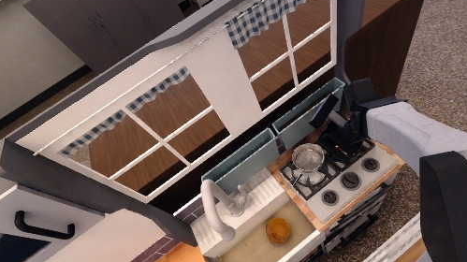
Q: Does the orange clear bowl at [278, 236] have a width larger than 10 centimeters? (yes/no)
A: No.
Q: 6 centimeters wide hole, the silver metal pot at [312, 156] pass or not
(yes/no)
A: No.
